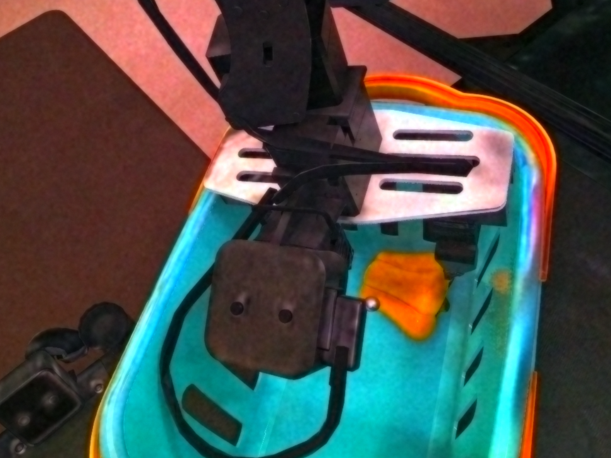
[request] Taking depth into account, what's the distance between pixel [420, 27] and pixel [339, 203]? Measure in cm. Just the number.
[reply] 36.2
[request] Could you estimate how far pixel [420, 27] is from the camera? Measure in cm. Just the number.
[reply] 54.1
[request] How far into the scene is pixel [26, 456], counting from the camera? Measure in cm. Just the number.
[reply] 40.0
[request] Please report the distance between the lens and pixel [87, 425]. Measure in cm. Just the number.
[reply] 40.4
